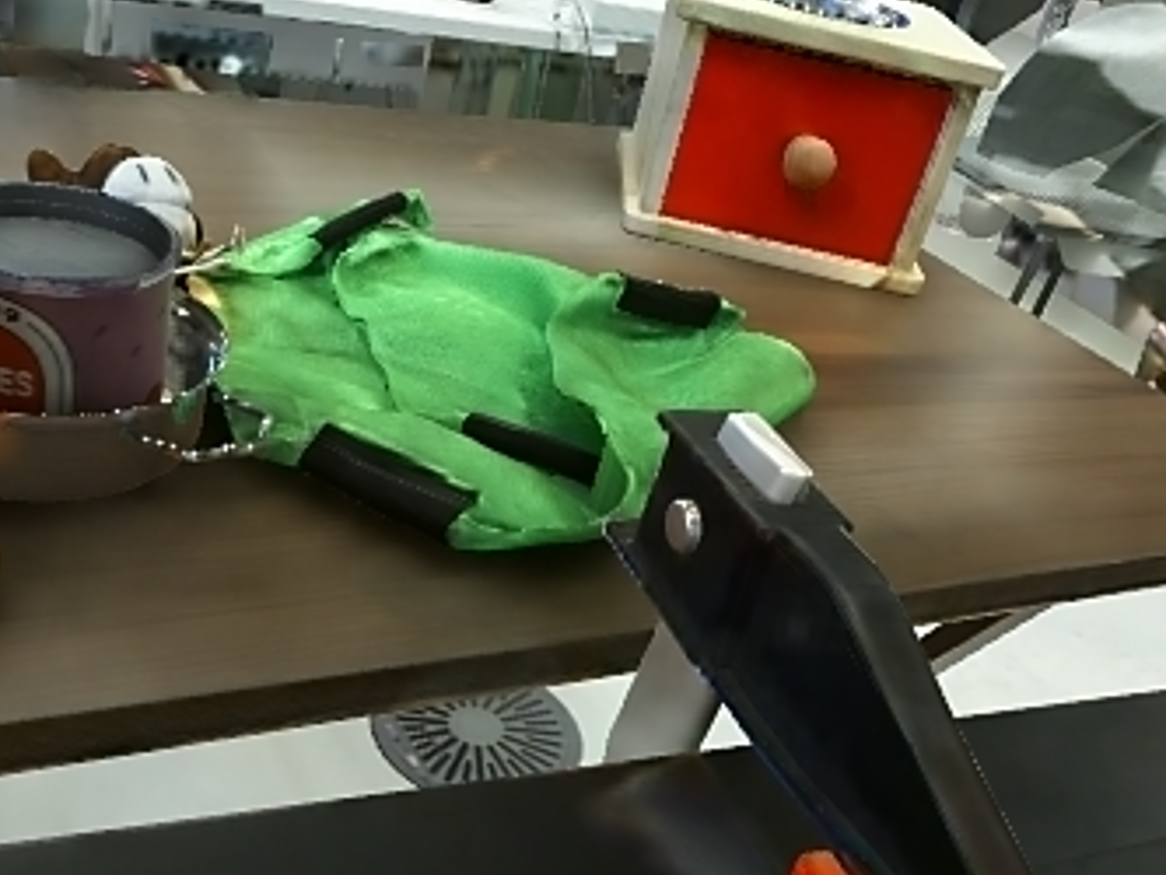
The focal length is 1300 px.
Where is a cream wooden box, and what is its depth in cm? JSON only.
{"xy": [817, 169], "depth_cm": 58.2}
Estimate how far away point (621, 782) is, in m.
0.191
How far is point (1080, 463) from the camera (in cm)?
49.7
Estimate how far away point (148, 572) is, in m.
0.318
